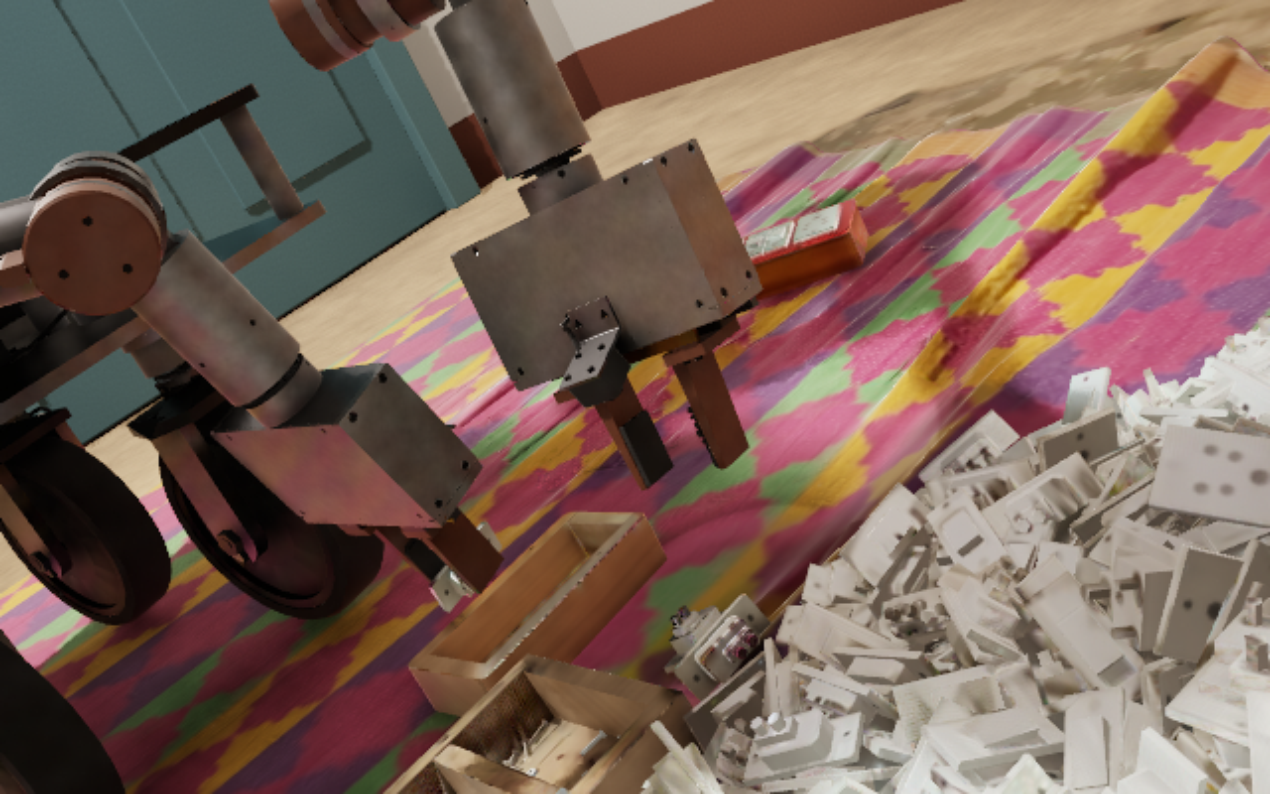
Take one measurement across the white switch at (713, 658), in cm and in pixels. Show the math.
True size ≈ 5.6 cm
Endpoints: (687, 688), (758, 609)
Size in the image = sqrt((758 - 687)^2 + (688 - 609)^2) = 106 px
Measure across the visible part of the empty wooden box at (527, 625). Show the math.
True size ≈ 17.8 cm
Endpoints: (438, 710), (644, 514)
Size in the image = sqrt((644 - 438)^2 + (710 - 514)^2) = 284 px
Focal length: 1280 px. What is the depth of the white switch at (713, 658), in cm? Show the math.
Distance = focal length * true size / size in the image = 1280 * 5.6 / 106 = 67.6 cm
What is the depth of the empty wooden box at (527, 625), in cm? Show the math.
Distance = focal length * true size / size in the image = 1280 * 17.8 / 284 = 80.2 cm
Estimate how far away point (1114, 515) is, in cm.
55.7
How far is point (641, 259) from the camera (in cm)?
61.9
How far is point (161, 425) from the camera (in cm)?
88.9
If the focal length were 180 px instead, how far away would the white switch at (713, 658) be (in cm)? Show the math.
Distance = focal length * true size / size in the image = 180 * 5.6 / 106 = 9.5 cm
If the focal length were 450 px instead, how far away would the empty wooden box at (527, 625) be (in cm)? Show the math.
Distance = focal length * true size / size in the image = 450 * 17.8 / 284 = 28.2 cm
